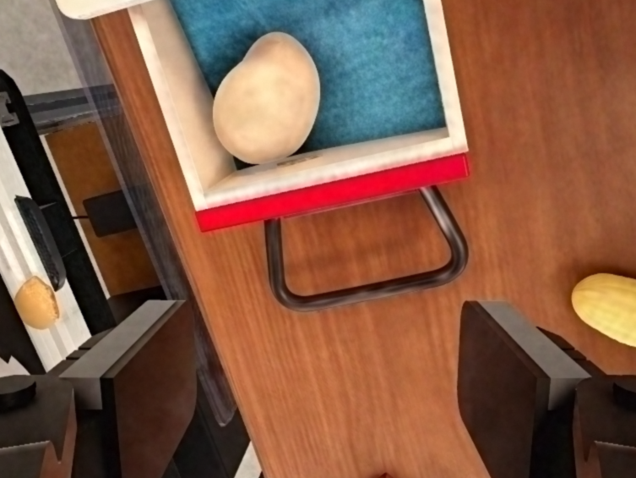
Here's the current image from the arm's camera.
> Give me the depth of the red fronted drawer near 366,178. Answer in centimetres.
22.5 centimetres
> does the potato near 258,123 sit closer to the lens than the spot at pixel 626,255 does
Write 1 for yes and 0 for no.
1
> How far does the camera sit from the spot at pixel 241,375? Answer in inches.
14.4 inches
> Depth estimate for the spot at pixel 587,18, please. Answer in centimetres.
27.0 centimetres
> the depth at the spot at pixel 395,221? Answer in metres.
0.316 metres
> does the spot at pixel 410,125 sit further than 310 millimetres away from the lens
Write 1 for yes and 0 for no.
0
